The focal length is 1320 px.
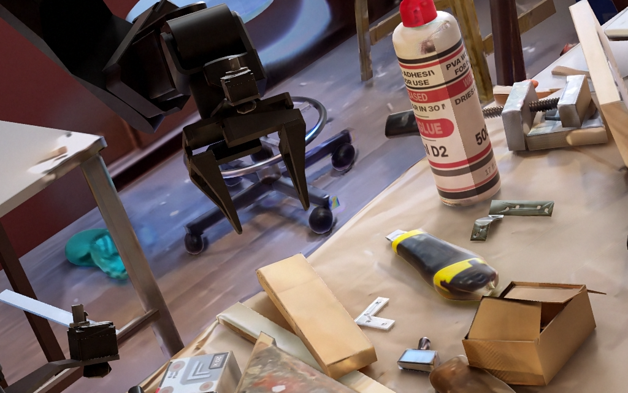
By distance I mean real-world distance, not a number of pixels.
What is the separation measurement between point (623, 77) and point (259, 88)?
0.423 m

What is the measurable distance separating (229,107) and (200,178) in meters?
0.080

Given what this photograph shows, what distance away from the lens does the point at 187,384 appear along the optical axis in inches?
42.43

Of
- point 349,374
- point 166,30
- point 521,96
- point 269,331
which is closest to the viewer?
point 349,374

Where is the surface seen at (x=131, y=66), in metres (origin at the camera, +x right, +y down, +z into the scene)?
(-0.193, -0.138, 1.392)

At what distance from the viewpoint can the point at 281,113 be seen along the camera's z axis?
3.881ft

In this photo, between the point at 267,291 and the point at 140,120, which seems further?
the point at 140,120

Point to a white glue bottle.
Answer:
[430, 96]

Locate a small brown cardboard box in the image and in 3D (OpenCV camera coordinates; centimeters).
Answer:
(500, 342), at (13.8, 10.8, 97.5)

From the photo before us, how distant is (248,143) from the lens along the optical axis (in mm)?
1218

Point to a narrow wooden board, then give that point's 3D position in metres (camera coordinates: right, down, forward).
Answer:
[594, 51], at (0.282, -0.145, 1.322)

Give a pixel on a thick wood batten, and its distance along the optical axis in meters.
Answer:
[335, 336], 1.090 meters

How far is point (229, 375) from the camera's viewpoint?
1087 mm

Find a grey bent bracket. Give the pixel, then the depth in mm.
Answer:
(526, 205), 1209 mm

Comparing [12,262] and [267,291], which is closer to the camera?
[267,291]

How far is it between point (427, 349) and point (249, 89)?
0.865 feet

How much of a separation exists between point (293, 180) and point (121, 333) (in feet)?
4.524

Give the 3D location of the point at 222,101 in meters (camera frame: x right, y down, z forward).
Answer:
(-0.080, -0.083, 1.149)

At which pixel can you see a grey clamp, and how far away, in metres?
(581, 121), 1.291 metres

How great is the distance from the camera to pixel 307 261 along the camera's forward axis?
4.026 feet

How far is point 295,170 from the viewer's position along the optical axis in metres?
1.185

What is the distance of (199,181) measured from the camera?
3.960 ft

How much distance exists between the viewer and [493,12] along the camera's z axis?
2.834m
